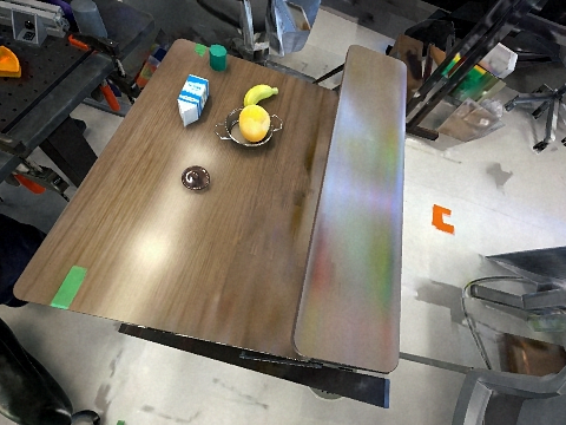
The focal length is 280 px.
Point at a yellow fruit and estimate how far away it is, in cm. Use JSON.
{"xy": [257, 115], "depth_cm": 55.1}
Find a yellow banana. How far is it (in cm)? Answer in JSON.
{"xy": [258, 91], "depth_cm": 62.7}
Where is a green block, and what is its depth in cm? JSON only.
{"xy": [217, 64], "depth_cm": 64.6}
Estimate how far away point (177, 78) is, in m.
0.627
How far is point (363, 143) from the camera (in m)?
0.492
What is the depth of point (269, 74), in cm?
69.8
